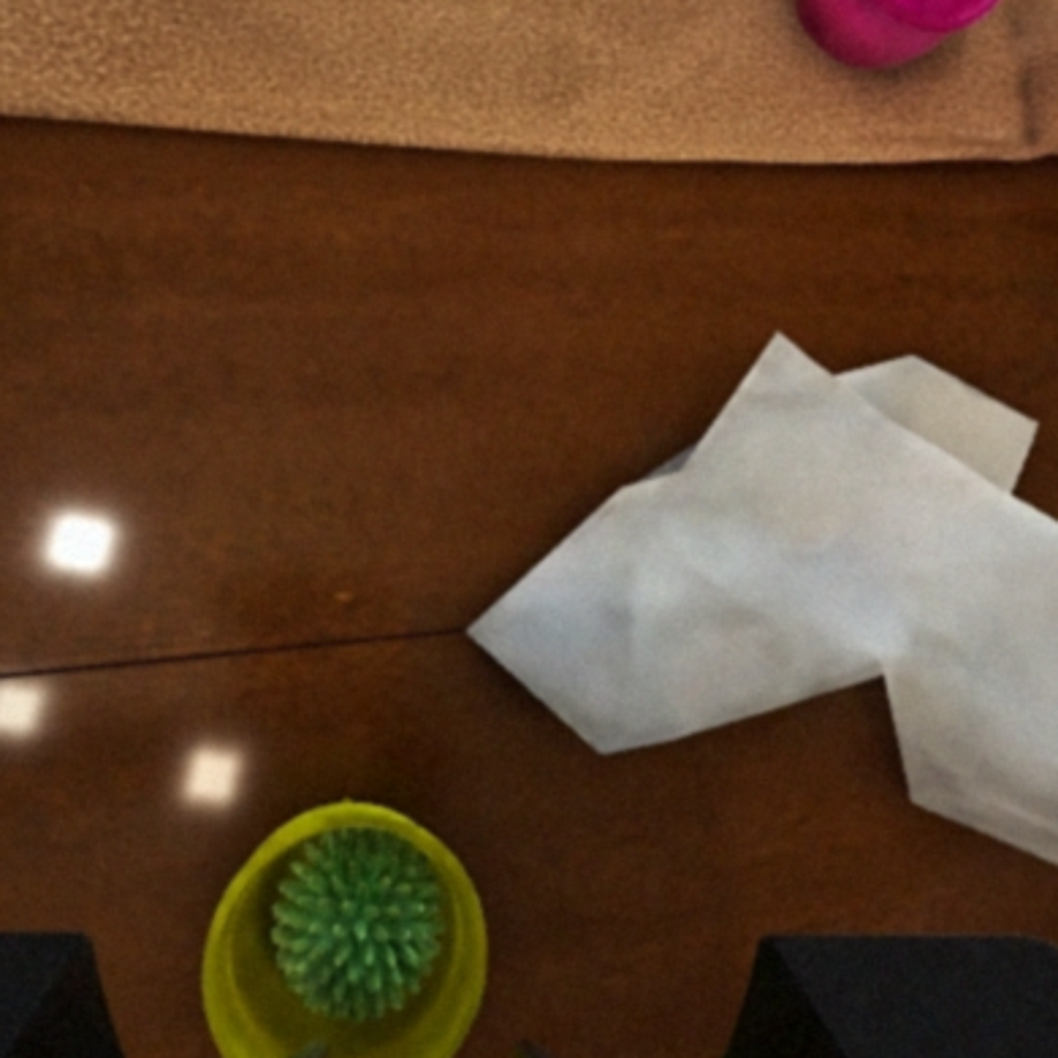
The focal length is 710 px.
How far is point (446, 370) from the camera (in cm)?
21.0
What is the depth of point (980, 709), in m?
0.188
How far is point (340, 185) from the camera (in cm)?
21.2
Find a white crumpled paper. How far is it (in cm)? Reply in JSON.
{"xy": [793, 473], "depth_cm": 20.5}
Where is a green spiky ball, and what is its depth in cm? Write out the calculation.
Location: (364, 929)
Edge pixels: (277, 926), (444, 926)
Apparent size = 444 - 277 = 167 px
Physical size ≈ 3.8 cm
Distance = focal length × physical size / apparent size = 710 × 3.8 / 167 = 16.2 cm
